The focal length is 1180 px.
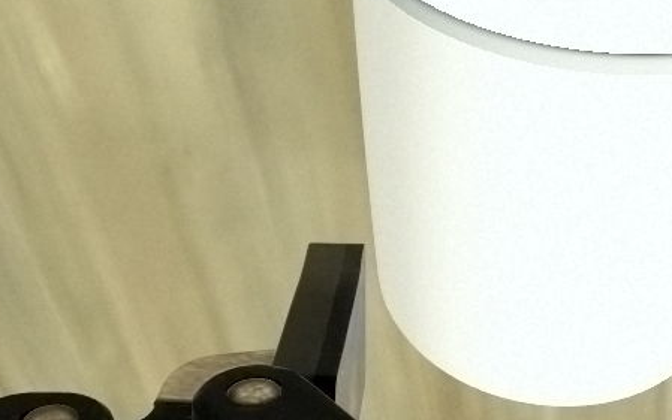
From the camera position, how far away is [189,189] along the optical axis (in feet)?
0.81

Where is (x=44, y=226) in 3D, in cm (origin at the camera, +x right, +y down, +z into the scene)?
(-6.0, 0.3, 25.0)

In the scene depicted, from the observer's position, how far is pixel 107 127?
0.23 meters

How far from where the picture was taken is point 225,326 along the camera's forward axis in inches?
10.76

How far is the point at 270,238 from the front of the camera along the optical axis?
257 millimetres

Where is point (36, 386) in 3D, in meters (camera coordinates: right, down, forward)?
(-0.069, 0.041, 0.282)

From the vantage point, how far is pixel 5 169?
239 mm

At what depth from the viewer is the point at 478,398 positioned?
298 mm

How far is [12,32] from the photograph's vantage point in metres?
0.22

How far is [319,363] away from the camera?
0.12 m

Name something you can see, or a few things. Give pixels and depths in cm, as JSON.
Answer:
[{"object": "white cup", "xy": [530, 242], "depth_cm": 16.8}]
